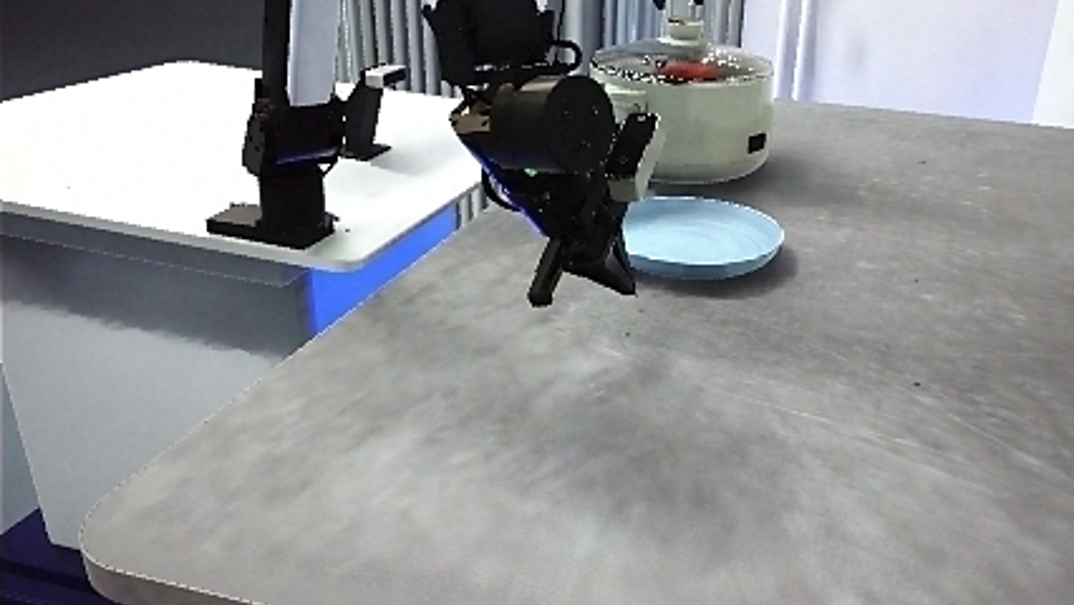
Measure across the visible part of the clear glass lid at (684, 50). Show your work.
Actual span ≈ 20.2 cm
Endpoints: (594, 50), (750, 50)
Apparent span = 750 − 594 = 156 px
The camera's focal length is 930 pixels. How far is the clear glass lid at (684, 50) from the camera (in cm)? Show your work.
Distance from the camera = focal length × actual span / apparent span = 930 × 20.2 / 156 = 120.4 cm
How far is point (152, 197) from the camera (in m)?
1.013
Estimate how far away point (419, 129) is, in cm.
134.2
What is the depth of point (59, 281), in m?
1.175
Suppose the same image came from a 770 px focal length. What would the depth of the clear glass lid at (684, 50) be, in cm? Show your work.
Distance from the camera = focal length × actual span / apparent span = 770 × 20.2 / 156 = 99.7 cm
